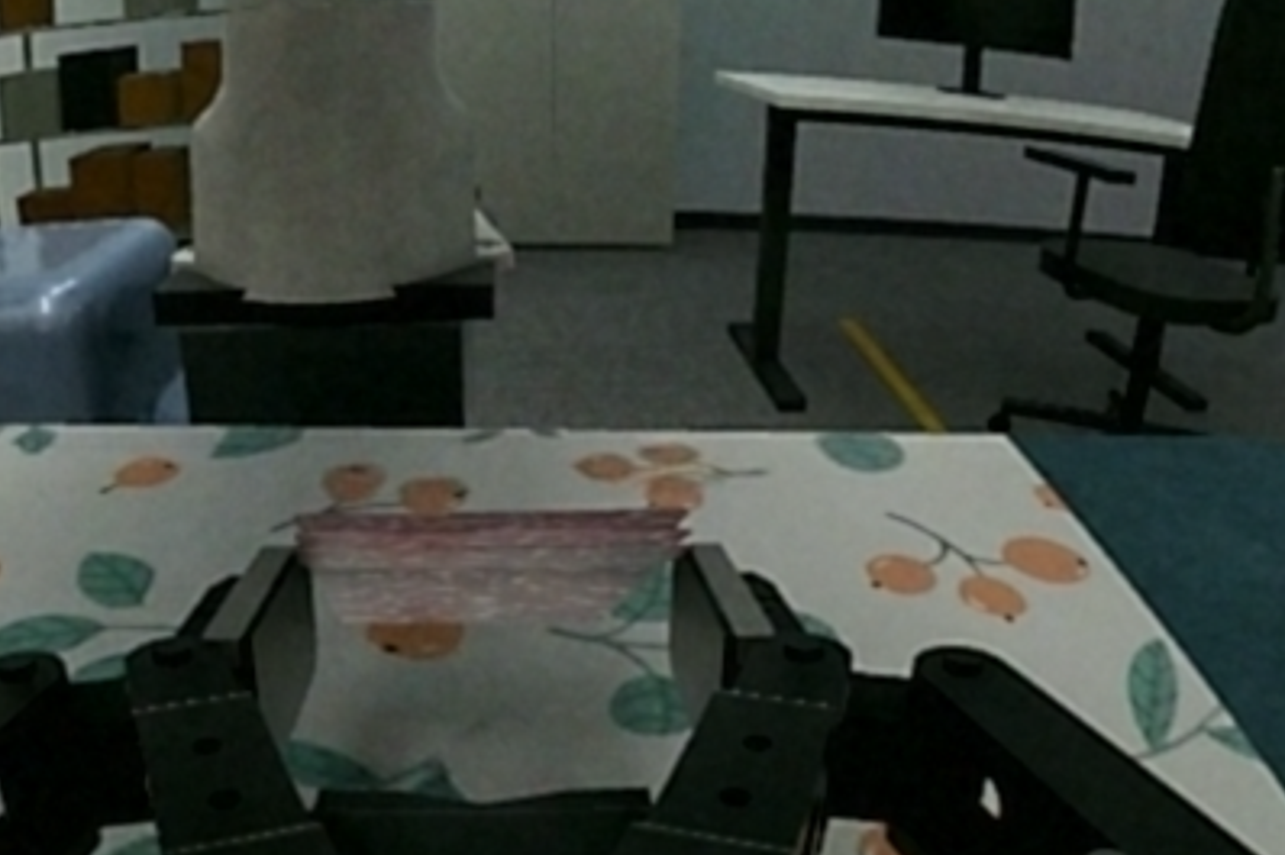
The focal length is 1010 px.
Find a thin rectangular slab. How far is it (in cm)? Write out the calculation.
Position in the image: (434, 592)
Endpoints: (323, 587), (645, 582)
Apparent size = sqrt((645 - 323)^2 + (587 - 582)^2) = 322 px
Actual size ≈ 5.7 cm
Depth = focal length * actual size / apparent size = 1010 * 5.7 / 322 = 17.9 cm
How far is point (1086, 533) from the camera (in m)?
0.289
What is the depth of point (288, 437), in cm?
35.3
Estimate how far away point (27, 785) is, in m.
0.101
